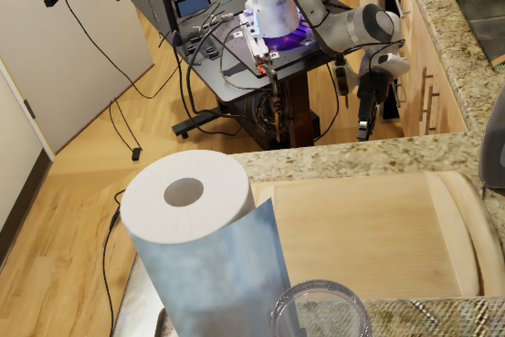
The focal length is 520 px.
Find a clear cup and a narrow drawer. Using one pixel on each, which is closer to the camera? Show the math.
Clear cup: at (317, 317), depth ~ 61.3 cm
Narrow drawer: at (404, 100), depth ~ 212.1 cm
Comparison: 61.3 < 212.1
Closer: clear cup
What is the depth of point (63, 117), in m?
2.77
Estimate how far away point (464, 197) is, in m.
0.94
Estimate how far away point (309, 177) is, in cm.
108.0
